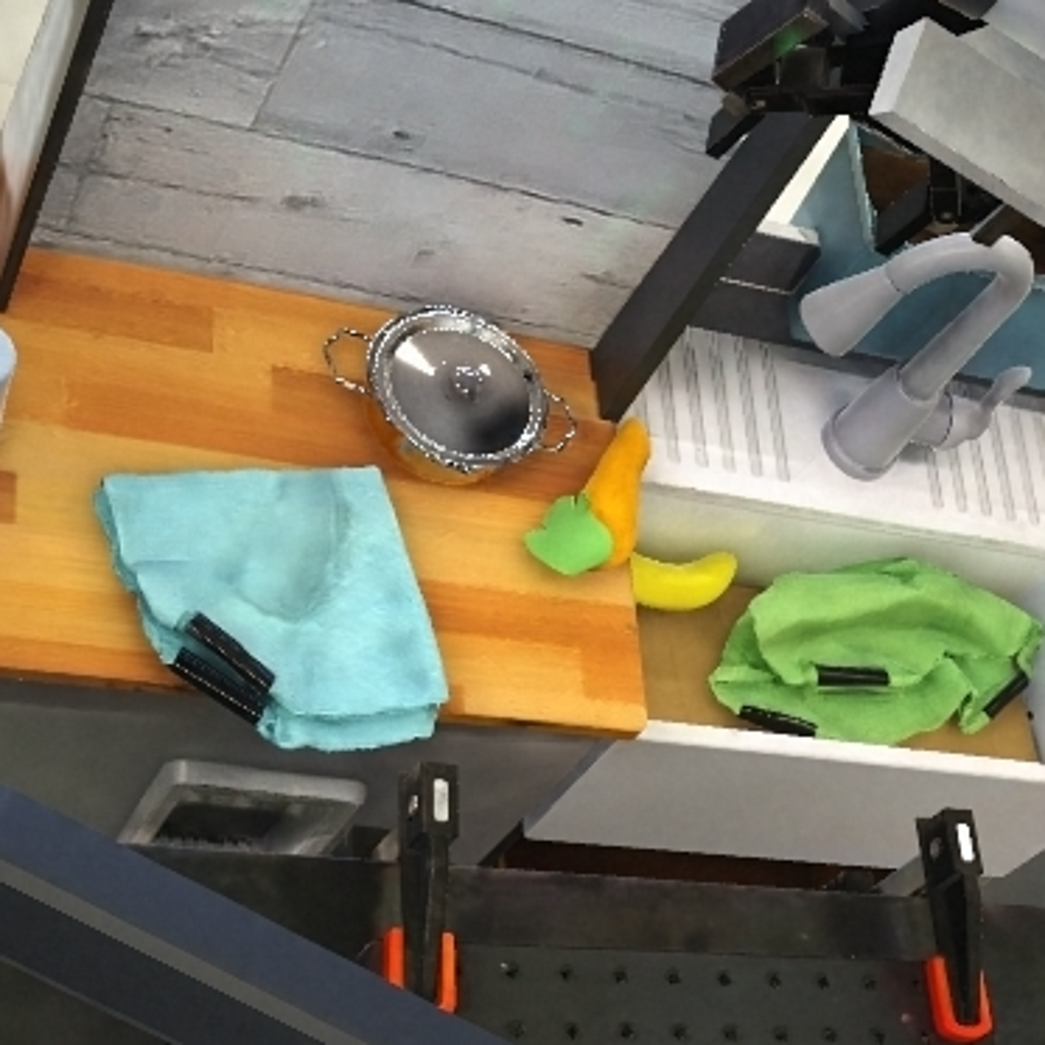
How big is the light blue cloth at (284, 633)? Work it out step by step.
Actual size ≈ 15.6 cm
Edges: (232, 470), (321, 750)
Size in pixels = √((321 - 232)² + (750 - 470)²) = 294 px
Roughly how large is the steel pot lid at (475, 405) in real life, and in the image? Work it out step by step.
Actual size ≈ 10.0 cm
Edges: (395, 325), (526, 456)
Size in pixels = √((526 - 395)² + (456 - 325)²) = 185 px
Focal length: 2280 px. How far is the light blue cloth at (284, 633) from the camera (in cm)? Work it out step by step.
Depth = focal length · actual size / size in pixels = 2280 · 15.6 / 294 = 121.0 cm
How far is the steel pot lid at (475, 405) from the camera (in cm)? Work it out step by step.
Depth = focal length · actual size / size in pixels = 2280 · 10.0 / 185 = 123.2 cm
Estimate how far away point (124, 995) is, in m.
0.593
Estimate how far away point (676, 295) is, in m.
1.238
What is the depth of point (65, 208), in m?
1.159
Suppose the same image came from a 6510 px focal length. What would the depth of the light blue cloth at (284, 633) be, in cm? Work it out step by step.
Depth = focal length · actual size / size in pixels = 6510 · 15.6 / 294 = 345.4 cm
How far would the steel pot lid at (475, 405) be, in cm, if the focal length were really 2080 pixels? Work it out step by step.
Depth = focal length · actual size / size in pixels = 2080 · 10.0 / 185 = 112.4 cm
